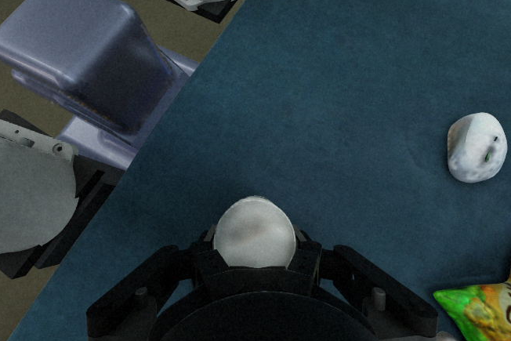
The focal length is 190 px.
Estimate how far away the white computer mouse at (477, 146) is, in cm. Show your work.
True size ≈ 9.8 cm
Endpoints: (477, 112), (477, 181)
Size in the image = 181 - 112 = 69 px
Depth = focal length · true size / size in the image = 190 · 9.8 / 69 = 27.0 cm
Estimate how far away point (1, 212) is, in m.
0.205
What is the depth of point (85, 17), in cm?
33.3
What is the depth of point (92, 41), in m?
0.323
